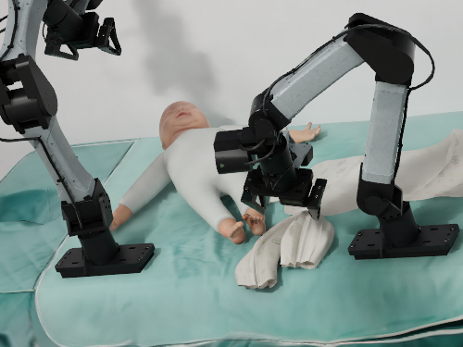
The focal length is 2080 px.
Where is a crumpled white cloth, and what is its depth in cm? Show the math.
Location: (309, 236)
Endpoints: (235, 272), (334, 227)
Size in pixels = √((334 - 235)² + (272 - 227)²) = 109 px
True size ≈ 20.0 cm
Distance = focal length · true size / size in pixels = 2080 · 20.0 / 109 = 381.7 cm
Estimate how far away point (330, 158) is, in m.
4.114
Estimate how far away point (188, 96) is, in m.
4.441
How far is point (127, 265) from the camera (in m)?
3.943
